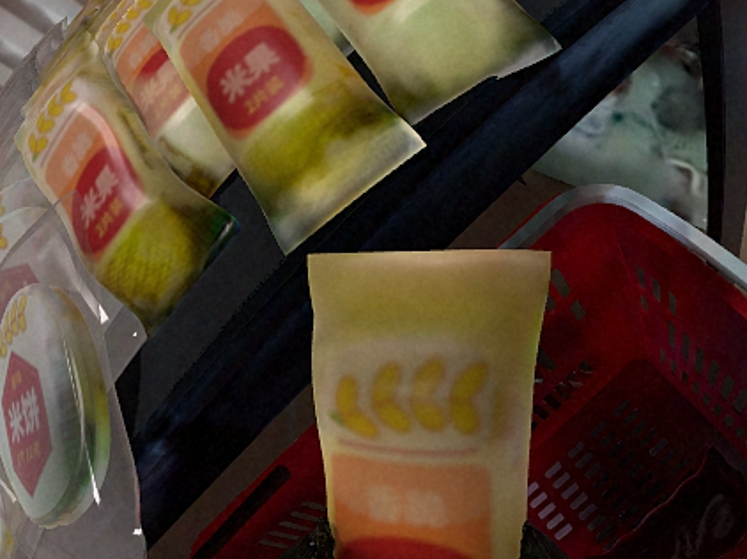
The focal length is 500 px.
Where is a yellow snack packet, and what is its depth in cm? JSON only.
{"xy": [423, 533], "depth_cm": 7.3}
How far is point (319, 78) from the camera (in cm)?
10.0
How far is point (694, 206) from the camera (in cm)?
51.2
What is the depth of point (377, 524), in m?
0.074
